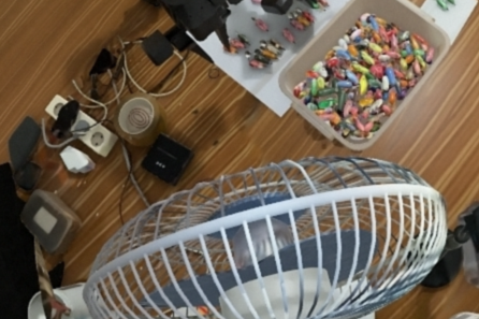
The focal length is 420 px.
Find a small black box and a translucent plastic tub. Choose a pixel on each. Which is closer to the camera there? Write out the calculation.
Small black box: at (173, 161), depth: about 83.2 cm
Translucent plastic tub: at (431, 32), depth: about 69.5 cm
Comparison: 69.5 < 83.2
Closer: translucent plastic tub
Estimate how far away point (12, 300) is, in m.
0.809
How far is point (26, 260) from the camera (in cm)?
87.4
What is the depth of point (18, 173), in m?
0.948
